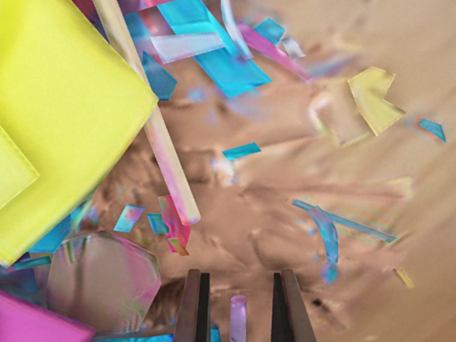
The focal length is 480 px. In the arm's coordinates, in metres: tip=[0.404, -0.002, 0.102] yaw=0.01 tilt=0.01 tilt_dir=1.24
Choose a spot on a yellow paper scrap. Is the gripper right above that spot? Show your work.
Yellow paper scrap: at (369, 81)
Where the gripper would land: (239, 285)
Error right in the image ≈ 0.039 m
Error up in the image ≈ 0.075 m
Image right, in the arm's axes = (cos(yaw), sin(yaw)) = (cos(0.01), sin(0.01)) = (1.000, 0.010)
Image up, in the arm's axes = (-sin(yaw), cos(yaw)) = (-0.010, 1.000)
Move = error right × image right + error up × image up = 0.039 × (1.000, 0.010) + 0.075 × (-0.010, 1.000) = (0.038, 0.075) m
New position = tip + move = (0.404, -0.002) + (0.038, 0.075) = (0.442, 0.073) m
Distance to move = √(0.038² + 0.075²) = 0.084 m
Lined up (within 0.02 m)? 0.084 ≥ 0.02, so no
